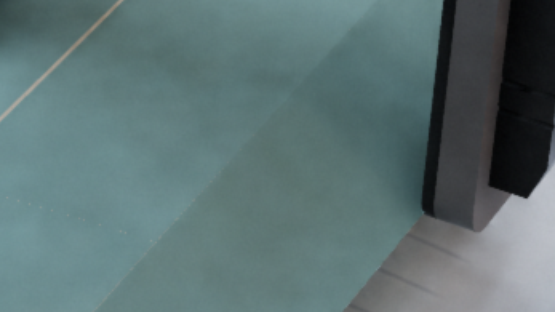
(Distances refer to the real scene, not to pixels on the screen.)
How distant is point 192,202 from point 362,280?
~2.2 cm
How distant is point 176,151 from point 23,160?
~1.8 cm
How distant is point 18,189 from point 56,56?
~2.9 cm
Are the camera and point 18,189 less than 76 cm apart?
Yes
